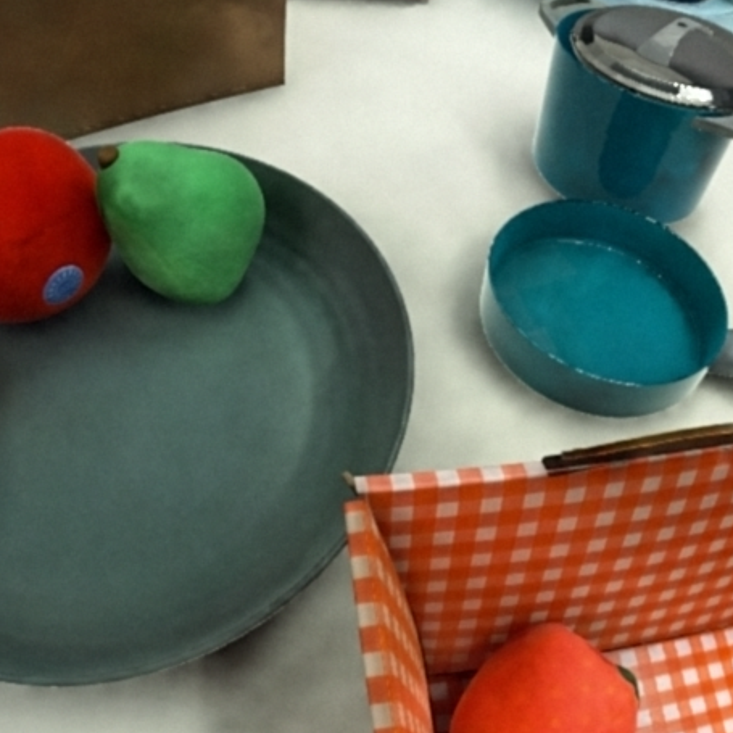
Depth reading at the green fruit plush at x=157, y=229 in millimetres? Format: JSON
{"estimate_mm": 276}

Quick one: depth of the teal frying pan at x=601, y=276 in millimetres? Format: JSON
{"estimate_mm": 341}

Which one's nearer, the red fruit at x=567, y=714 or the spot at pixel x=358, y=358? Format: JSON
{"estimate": "red fruit at x=567, y=714"}

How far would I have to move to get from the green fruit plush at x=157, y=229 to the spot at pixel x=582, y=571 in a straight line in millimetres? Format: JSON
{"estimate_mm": 198}

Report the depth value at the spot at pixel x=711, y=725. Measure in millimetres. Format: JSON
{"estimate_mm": 204}

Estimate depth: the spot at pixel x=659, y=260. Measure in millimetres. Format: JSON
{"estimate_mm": 342}

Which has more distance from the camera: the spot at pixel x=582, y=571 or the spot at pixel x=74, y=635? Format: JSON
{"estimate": "spot at pixel x=74, y=635"}

